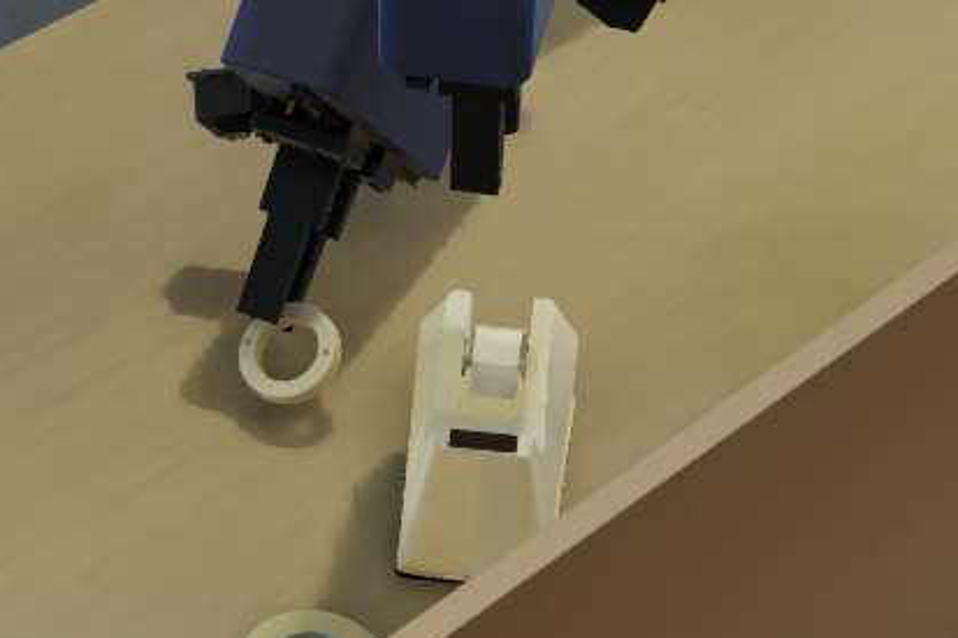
[request] How wide does the empty white tape core measure? Give it in metres.
[reply] 0.04 m
[request] Work out how far the white tape hub insert is from the camera's viewpoint. Give it in metres.
[reply] 1.22 m
[request] How far into the scene is the empty white tape core, counting from the camera? Give it in metres.
[reply] 1.24 m
